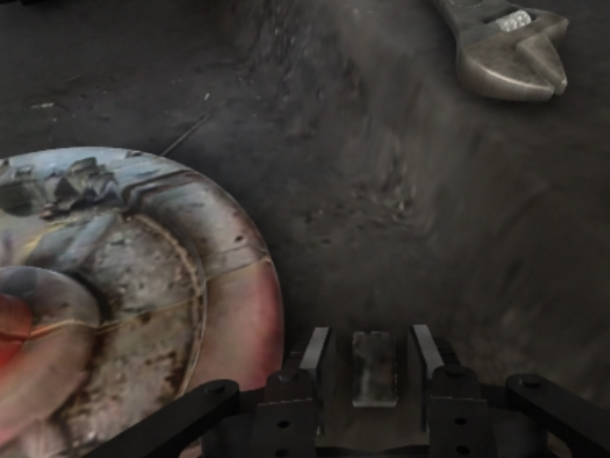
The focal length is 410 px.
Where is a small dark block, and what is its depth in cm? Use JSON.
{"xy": [381, 363], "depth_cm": 16.3}
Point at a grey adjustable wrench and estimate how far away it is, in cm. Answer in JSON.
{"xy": [508, 65], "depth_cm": 15.9}
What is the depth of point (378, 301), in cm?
18.7
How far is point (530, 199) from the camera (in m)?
0.148
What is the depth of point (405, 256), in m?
0.200
